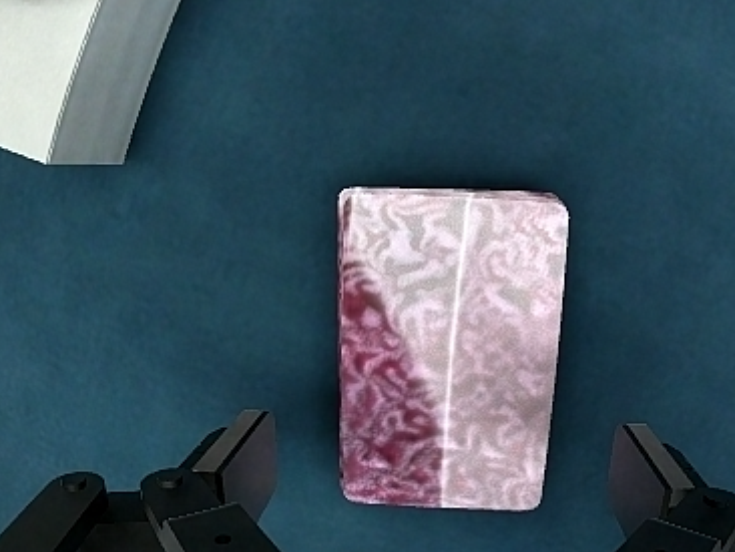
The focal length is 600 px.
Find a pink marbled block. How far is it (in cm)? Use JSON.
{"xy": [462, 414], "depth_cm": 16.0}
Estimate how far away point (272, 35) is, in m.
0.147
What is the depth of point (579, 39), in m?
0.147
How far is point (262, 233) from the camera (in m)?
0.160
